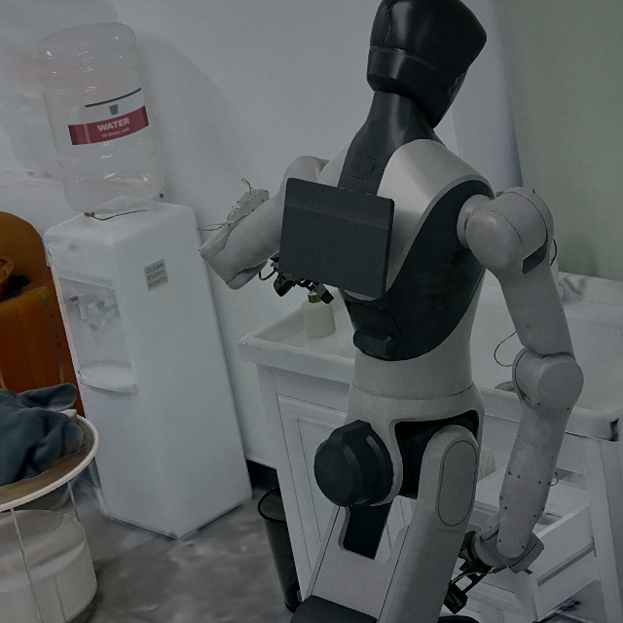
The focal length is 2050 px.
| the white water dispenser seen at (x=132, y=314) to the white bottle seen at (x=322, y=322) dist | 92cm |
| closest to lens, point (x=338, y=174) or the white bottle seen at (x=322, y=322) | point (x=338, y=174) |
| distance from camera to the water jug seen at (x=104, y=60) | 513cm |
| camera proximity point (x=590, y=536) vs the white water dispenser seen at (x=132, y=314) | point (x=590, y=536) |
| point (x=239, y=274) camera depth | 402cm |
| point (x=194, y=437) depth (from camera) | 546cm |
